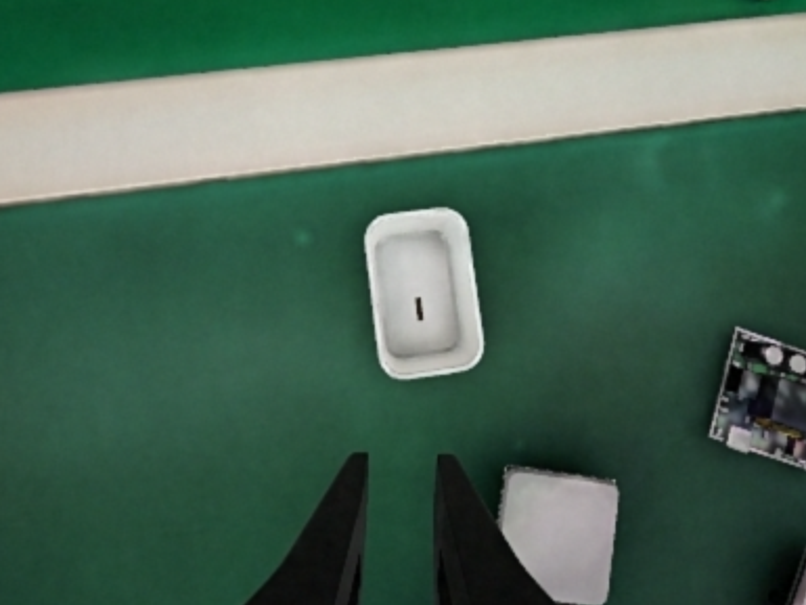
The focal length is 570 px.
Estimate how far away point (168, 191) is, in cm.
19.5
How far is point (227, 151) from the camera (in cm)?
19.5
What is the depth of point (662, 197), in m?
0.212
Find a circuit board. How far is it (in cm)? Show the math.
Pixel: (769, 394)
Opposite edges: (765, 456), (795, 347)
Apparent size = √((795 − 765)² + (456 − 347)²) = 113 px
Real size ≈ 4.0 cm
Distance from the camera = focal length × real size / apparent size = 570 × 4.0 / 113 = 20.2 cm
